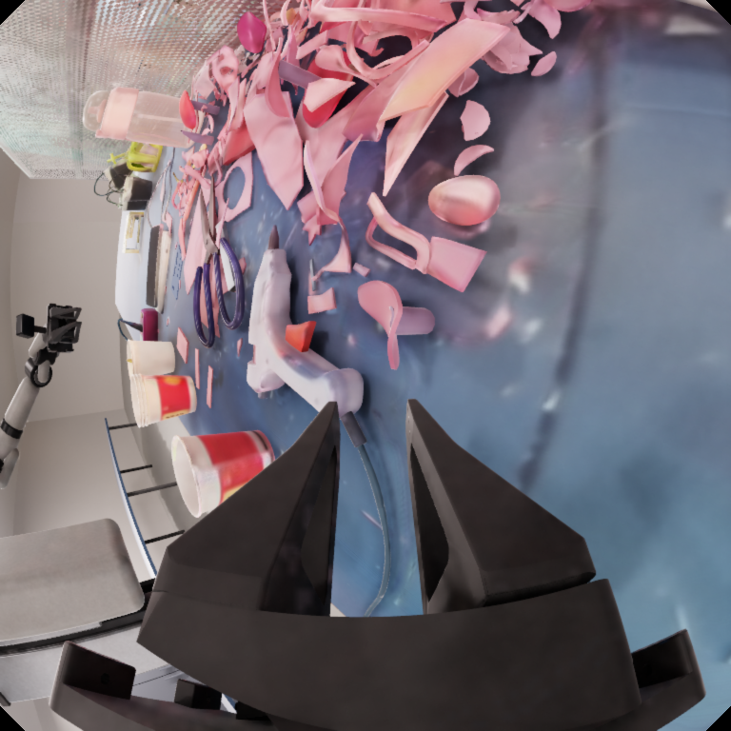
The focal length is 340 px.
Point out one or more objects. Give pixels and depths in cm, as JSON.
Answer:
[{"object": "curved pink scrap", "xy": [371, 296], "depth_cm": 17.4}, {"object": "scissors", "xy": [208, 237], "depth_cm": 33.9}, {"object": "white hot glue gun", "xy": [308, 368], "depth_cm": 20.7}]

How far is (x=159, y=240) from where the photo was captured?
51.2 centimetres

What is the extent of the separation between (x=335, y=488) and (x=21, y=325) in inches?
28.84

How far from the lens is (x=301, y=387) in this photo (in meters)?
0.210

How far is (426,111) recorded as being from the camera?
0.419 ft

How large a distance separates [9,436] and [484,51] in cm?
99.4

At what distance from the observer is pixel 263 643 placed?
0.033m

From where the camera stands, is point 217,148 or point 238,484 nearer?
point 238,484

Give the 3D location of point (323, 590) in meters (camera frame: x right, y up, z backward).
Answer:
(-0.012, -0.063, -0.081)

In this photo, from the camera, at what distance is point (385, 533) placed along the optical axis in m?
0.193

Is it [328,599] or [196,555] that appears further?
[328,599]

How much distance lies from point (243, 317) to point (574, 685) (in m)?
0.326

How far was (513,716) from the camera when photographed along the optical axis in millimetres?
23

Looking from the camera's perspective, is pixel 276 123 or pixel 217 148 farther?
pixel 217 148

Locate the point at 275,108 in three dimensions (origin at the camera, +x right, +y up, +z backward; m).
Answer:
(-0.058, 0.165, -0.173)

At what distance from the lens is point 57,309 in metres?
0.486

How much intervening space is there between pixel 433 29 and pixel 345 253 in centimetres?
14.3

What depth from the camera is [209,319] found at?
353 millimetres
